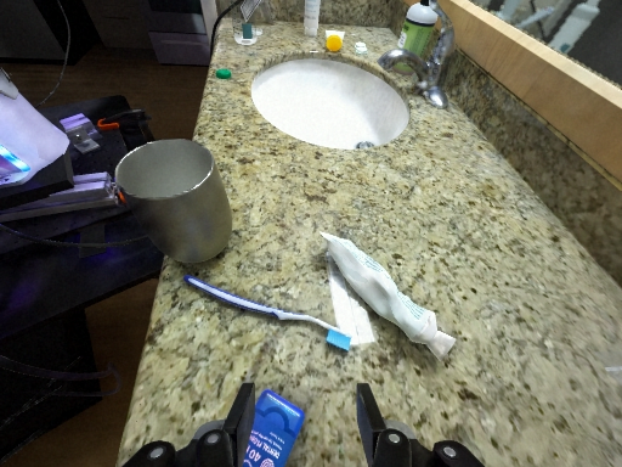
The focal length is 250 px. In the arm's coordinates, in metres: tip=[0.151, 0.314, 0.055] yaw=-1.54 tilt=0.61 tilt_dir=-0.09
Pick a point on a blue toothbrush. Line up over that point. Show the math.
Blue toothbrush: at (334, 335)
Going straight down, the gripper lands at: (298, 401)
Gap right in the picture ≈ 0.033 m
Gap up in the picture ≈ 0.053 m
Picture right, in the arm's axes = (cos(yaw), sin(yaw)) = (cos(-1.54), sin(-1.54)) = (0.031, -1.000)
Picture up, in the arm's axes = (-sin(yaw), cos(yaw)) = (1.000, 0.031)
Move = gap right × picture right + gap up × picture up = 0.033 × (0.031, -1.000) + 0.053 × (1.000, 0.031) = (0.054, -0.031) m
Target = tip + move = (0.151, 0.314) + (0.054, -0.031) = (0.205, 0.283) m
Distance to move = √(0.054² + (-0.031)²) = 0.062 m
Lined up before the move (within 0.02 m)? 0.062 ≥ 0.02, so no
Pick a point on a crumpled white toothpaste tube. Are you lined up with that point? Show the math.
Crumpled white toothpaste tube: at (369, 286)
Going straight down, the gripper lands at: (298, 401)
Gap right in the picture ≈ 0.070 m
Gap up in the picture ≈ 0.100 m
Picture right, in the arm's axes = (cos(yaw), sin(yaw)) = (cos(-1.54), sin(-1.54)) = (0.031, -1.000)
Picture up, in the arm's axes = (-sin(yaw), cos(yaw)) = (1.000, 0.031)
Move = gap right × picture right + gap up × picture up = 0.070 × (0.031, -1.000) + 0.100 × (1.000, 0.031) = (0.102, -0.067) m
Target = tip + move = (0.151, 0.314) + (0.102, -0.067) = (0.253, 0.247) m
Distance to move = √(0.102² + (-0.067)²) = 0.122 m
Lined up (within 0.02 m)? 0.122 ≥ 0.02, so no
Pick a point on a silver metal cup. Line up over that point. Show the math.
Silver metal cup: at (179, 204)
Going straight down, the gripper lands at: (298, 401)
Gap right in the picture ≈ -0.105 m
Gap up in the picture ≈ 0.129 m
Picture right, in the arm's axes = (cos(yaw), sin(yaw)) = (cos(-1.54), sin(-1.54)) = (0.031, -1.000)
Picture up, in the arm's axes = (-sin(yaw), cos(yaw)) = (1.000, 0.031)
Move = gap right × picture right + gap up × picture up = -0.105 × (0.031, -1.000) + 0.129 × (1.000, 0.031) = (0.126, 0.109) m
Target = tip + move = (0.151, 0.314) + (0.126, 0.109) = (0.277, 0.423) m
Distance to move = √(0.126² + 0.109²) = 0.167 m
Lined up before the move (within 0.02 m)? 0.167 ≥ 0.02, so no
